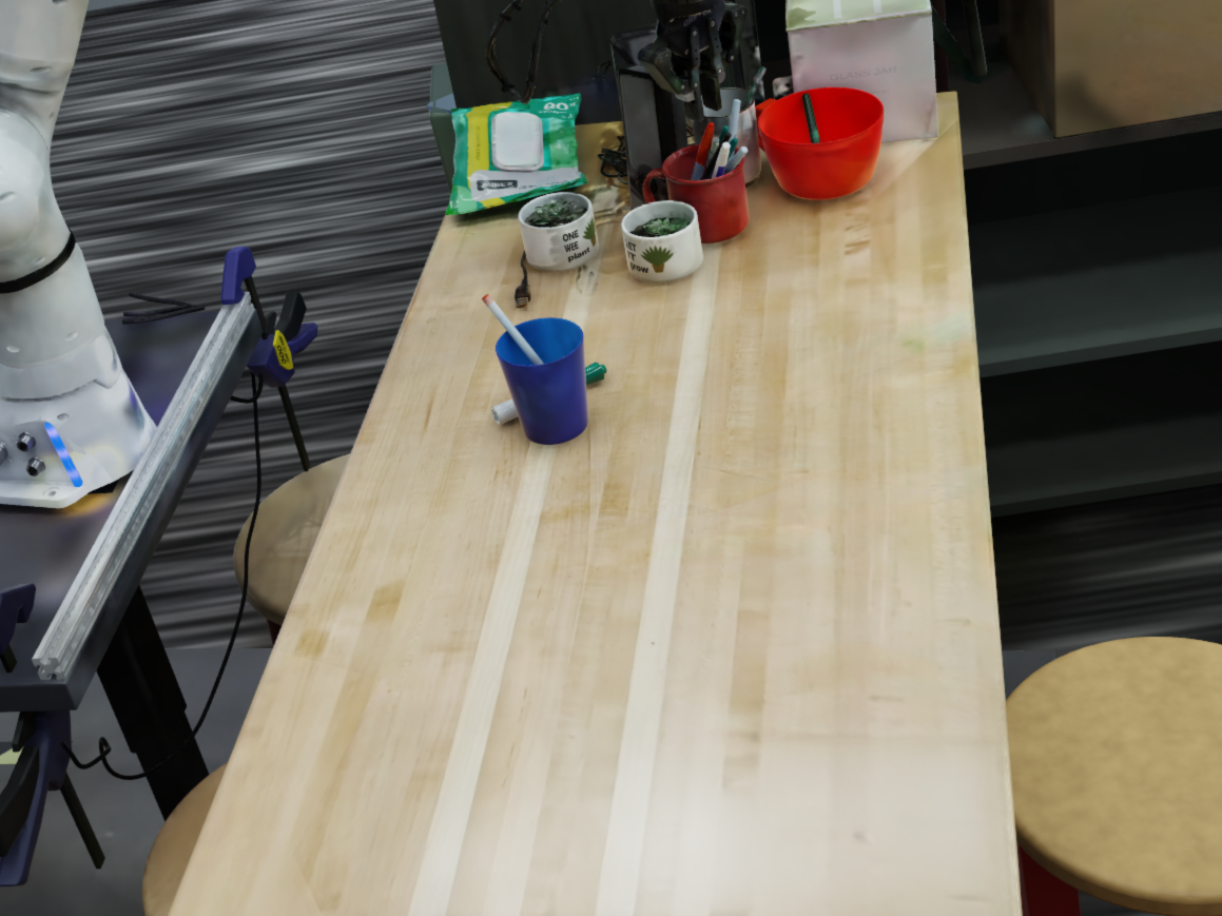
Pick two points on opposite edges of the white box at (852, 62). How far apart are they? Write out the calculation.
Actual span ~ 15.7 cm
Opposite edges: (792, 70), (934, 53)
Apparent span = sqrt((934 - 792)**2 + (70 - 53)**2) = 143 px
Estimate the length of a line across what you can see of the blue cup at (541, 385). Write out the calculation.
Actual span ~ 11.8 cm
Opposite edges: (538, 318), (545, 444)
Apparent span = sqrt((545 - 538)**2 + (444 - 318)**2) = 126 px
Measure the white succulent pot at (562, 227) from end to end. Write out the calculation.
Actual span ~ 8.0 cm
Opposite edges: (523, 238), (595, 225)
Apparent span = sqrt((595 - 523)**2 + (238 - 225)**2) = 73 px
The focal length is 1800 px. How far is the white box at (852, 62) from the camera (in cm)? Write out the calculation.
Depth = focal length * actual span / apparent span = 1800 * 15.7 / 143 = 197.6 cm
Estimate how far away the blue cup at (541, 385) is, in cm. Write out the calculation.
Depth = focal length * actual span / apparent span = 1800 * 11.8 / 126 = 168.6 cm
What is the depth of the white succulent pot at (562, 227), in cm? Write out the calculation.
Depth = focal length * actual span / apparent span = 1800 * 8.0 / 73 = 197.3 cm
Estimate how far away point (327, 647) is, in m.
1.488
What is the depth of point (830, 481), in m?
1.561
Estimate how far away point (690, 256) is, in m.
1.874
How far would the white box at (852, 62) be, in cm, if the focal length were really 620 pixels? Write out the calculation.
Depth = focal length * actual span / apparent span = 620 * 15.7 / 143 = 68.1 cm
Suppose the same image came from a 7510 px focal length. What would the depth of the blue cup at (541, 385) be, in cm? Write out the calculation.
Depth = focal length * actual span / apparent span = 7510 * 11.8 / 126 = 703.3 cm
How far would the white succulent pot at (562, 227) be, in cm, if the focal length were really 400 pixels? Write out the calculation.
Depth = focal length * actual span / apparent span = 400 * 8.0 / 73 = 43.8 cm
